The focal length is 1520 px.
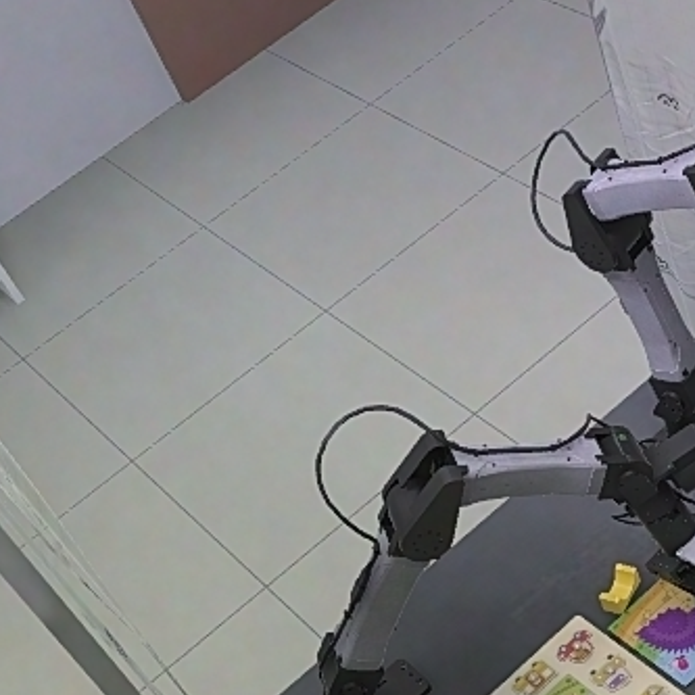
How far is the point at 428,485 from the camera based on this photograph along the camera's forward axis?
5.582 feet

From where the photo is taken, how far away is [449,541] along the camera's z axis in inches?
68.20

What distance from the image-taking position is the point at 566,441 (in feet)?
5.738

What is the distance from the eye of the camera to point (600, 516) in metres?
2.077

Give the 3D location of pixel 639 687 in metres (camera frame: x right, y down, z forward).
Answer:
(0.363, 0.424, 1.847)

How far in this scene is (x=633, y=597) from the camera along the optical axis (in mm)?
1957

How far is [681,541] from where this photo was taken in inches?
71.49

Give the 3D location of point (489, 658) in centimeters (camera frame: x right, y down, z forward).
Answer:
(18.5, 40.9, 197.0)

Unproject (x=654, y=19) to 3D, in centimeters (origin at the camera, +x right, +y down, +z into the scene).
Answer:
(39.3, -41.9, 196.8)

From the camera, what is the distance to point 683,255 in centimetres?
225.2

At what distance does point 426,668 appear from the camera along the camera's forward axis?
199.4 centimetres

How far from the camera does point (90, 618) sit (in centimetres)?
183.3
